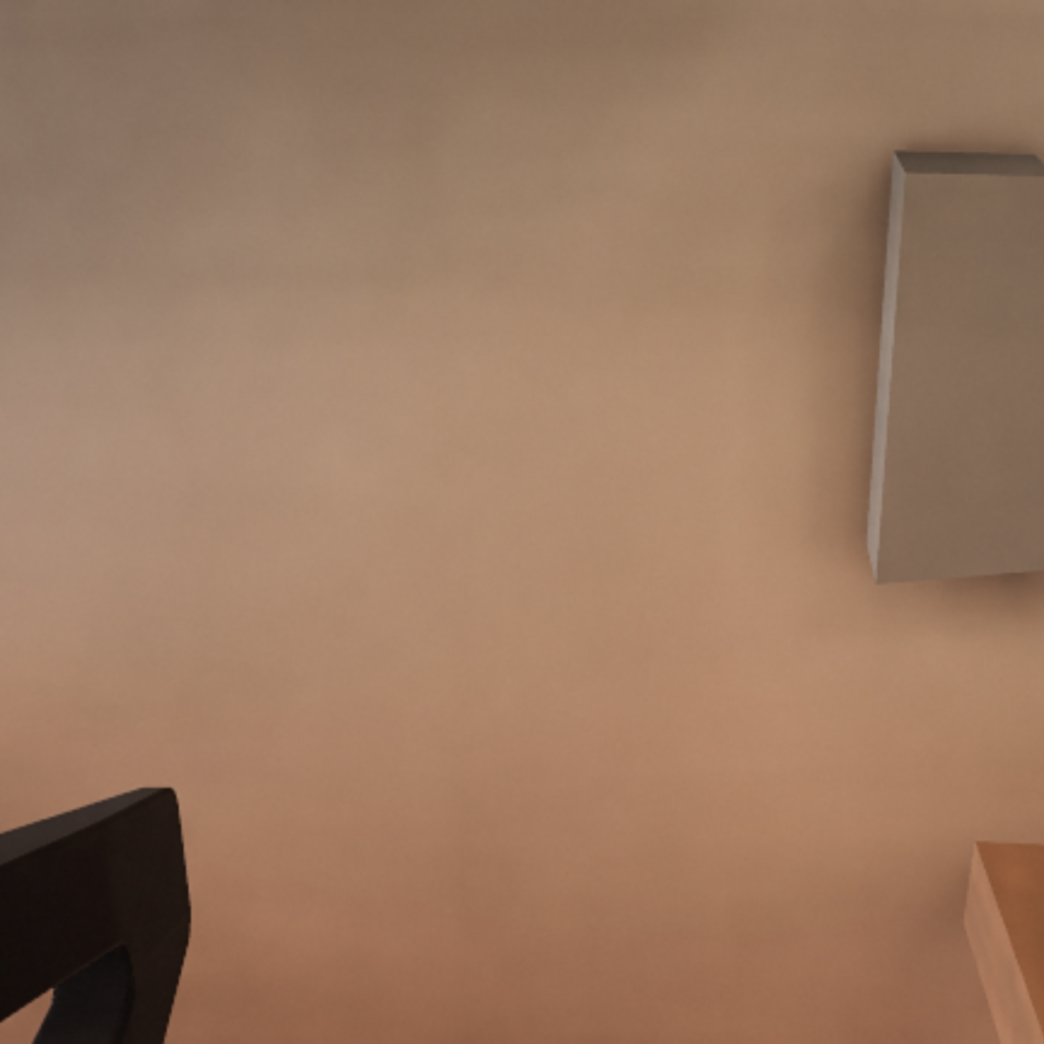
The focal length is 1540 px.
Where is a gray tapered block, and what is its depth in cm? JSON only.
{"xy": [972, 421], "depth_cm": 54.6}
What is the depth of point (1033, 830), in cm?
64.5
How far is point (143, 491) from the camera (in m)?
0.599
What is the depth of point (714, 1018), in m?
0.680
